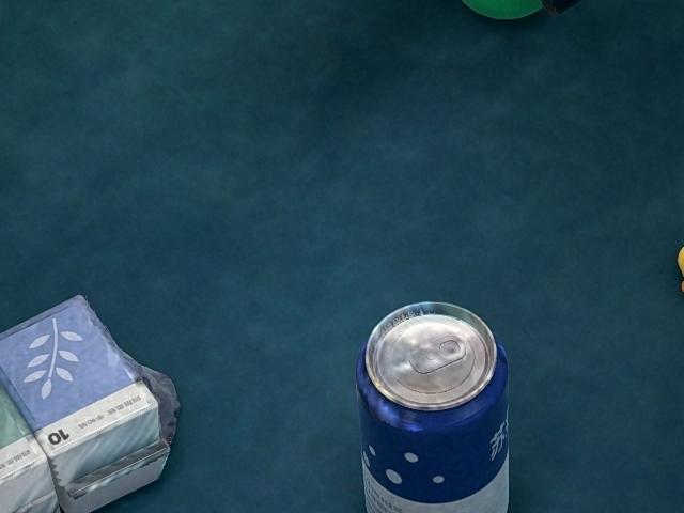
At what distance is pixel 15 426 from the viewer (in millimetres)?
1129

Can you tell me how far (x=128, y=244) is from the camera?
1.257 meters

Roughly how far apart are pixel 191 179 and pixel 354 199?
3.25 inches

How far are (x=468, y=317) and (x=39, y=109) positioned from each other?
33.4 cm

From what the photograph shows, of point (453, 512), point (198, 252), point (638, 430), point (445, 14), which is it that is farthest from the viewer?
point (445, 14)

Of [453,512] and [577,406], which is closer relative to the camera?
[453,512]

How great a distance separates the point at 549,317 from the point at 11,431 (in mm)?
263

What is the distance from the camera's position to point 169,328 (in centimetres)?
122.4

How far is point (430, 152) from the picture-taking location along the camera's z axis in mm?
1283

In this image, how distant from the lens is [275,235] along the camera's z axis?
4.118 ft

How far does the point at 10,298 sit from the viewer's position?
4.067 feet

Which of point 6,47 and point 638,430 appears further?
point 6,47

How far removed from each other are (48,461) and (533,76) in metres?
0.345

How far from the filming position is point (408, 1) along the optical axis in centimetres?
134.8

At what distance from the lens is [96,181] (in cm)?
128.3

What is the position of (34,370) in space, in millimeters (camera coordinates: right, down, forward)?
(-137, 51, 1147)

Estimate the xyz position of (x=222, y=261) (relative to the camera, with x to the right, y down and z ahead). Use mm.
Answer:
(-58, 2, 1247)

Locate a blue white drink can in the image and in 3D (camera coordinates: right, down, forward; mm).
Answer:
(448, 453), at (44, 81, 1061)
